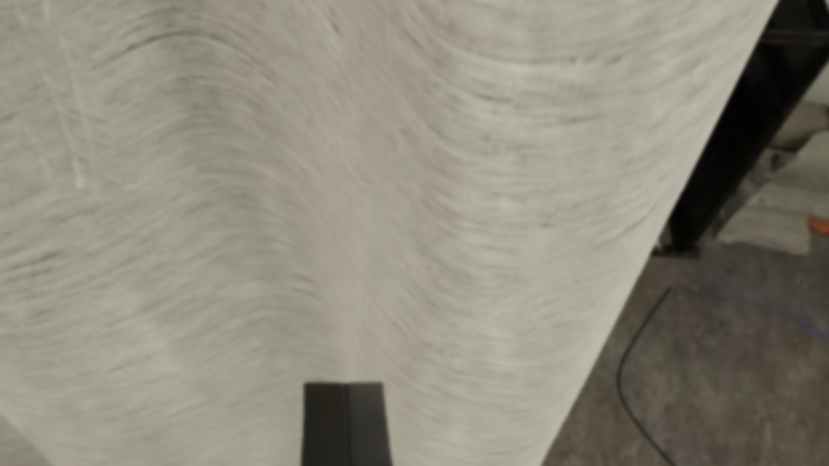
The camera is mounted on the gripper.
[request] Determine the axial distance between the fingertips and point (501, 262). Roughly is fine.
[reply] Approx. 0.08 m
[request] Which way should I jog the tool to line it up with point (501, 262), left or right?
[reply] Right
